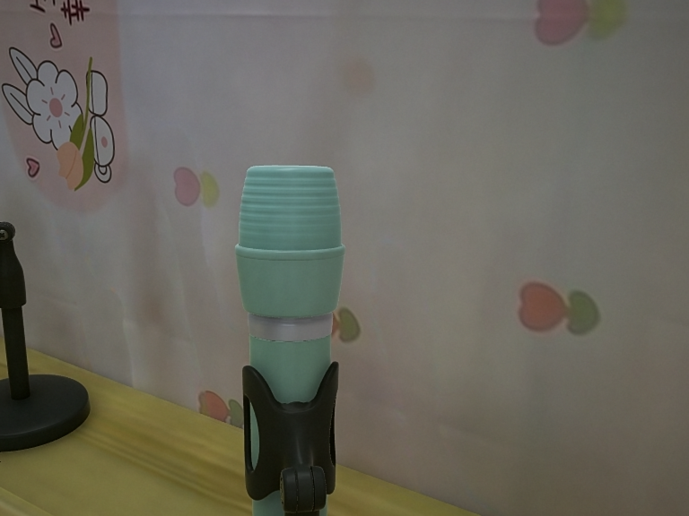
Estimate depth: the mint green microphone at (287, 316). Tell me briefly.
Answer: Roughly 27.3 cm.
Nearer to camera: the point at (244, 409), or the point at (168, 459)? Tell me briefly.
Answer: The point at (244, 409) is in front.
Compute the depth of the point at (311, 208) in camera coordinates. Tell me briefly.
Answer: 26.9 cm, roughly.
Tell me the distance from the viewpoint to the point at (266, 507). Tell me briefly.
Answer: About 28.9 cm from the camera.
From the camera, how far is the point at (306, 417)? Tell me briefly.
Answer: 27.7 cm or so.
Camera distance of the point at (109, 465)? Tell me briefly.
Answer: Around 56.1 cm.
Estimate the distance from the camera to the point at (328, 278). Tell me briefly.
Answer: It's 27.6 cm away.
